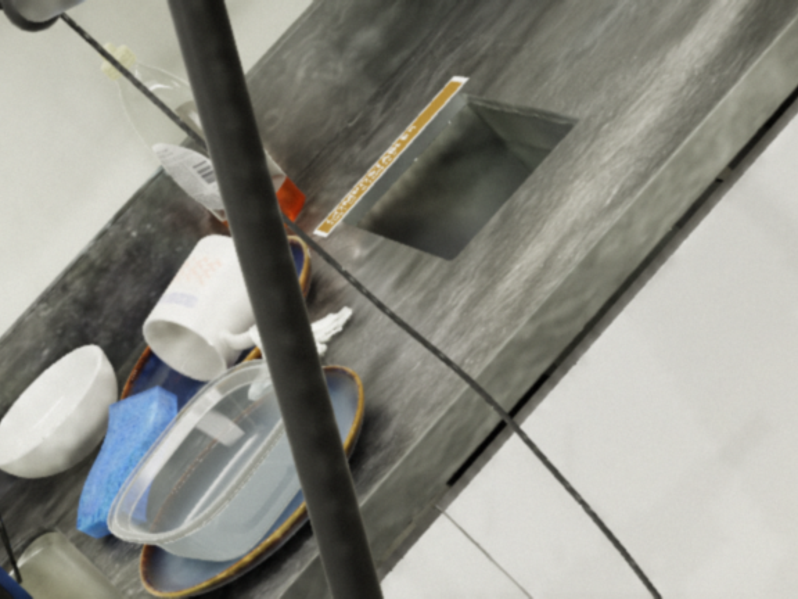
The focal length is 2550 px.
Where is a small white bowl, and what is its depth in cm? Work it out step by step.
Pixel: (61, 430)
Endpoints: (6, 472), (112, 366)
Span in pixels = √((112 - 6)² + (472 - 366)²) = 150 px
Real span ≈ 12.8 cm
Depth = focal length × real span / span in pixels = 2550 × 12.8 / 150 = 217.6 cm
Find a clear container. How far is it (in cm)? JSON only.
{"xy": [238, 498], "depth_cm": 180.7}
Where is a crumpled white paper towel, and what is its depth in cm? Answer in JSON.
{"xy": [329, 330], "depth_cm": 203.2}
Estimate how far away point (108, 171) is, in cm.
232.7
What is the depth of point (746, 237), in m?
1.880
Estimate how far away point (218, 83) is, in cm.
112.7
